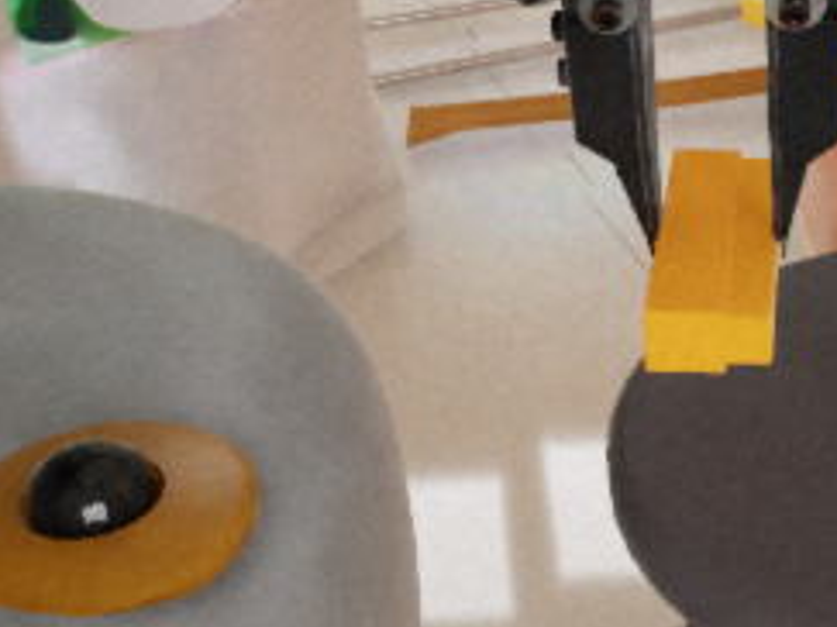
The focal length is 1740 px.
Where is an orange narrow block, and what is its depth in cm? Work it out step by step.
Position in the image: (700, 215)
Opposite edges: (654, 260), (777, 260)
Apparent size = 777 − 654 = 123 px
True size ≈ 2.3 cm
Distance = focal length × true size / apparent size = 1740 × 2.3 / 123 = 32.5 cm
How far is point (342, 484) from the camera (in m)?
0.59
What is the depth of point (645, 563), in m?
0.32
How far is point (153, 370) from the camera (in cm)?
61.0
